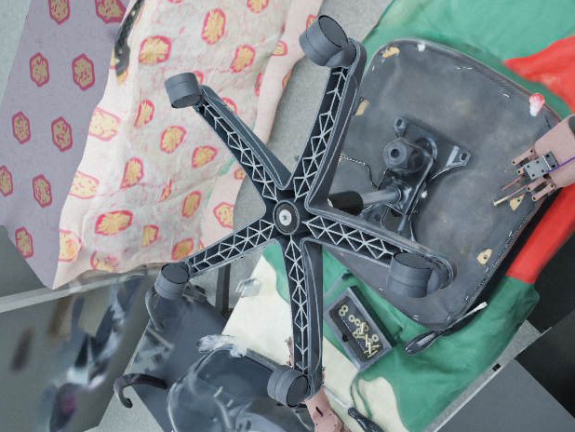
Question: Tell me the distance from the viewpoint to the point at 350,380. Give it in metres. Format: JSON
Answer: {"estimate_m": 1.47}

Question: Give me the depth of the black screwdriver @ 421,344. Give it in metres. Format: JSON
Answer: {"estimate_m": 1.31}

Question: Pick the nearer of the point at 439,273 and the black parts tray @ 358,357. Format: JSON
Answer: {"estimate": "point at 439,273"}

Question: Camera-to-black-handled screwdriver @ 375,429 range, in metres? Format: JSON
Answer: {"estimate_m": 1.41}

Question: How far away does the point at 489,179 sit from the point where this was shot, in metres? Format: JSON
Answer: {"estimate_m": 1.17}

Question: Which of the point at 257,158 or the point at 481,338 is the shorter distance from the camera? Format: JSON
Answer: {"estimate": "point at 257,158"}

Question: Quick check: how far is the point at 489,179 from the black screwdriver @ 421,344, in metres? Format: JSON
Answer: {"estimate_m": 0.39}

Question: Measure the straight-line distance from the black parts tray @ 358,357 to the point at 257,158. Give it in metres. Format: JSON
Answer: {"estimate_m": 0.62}

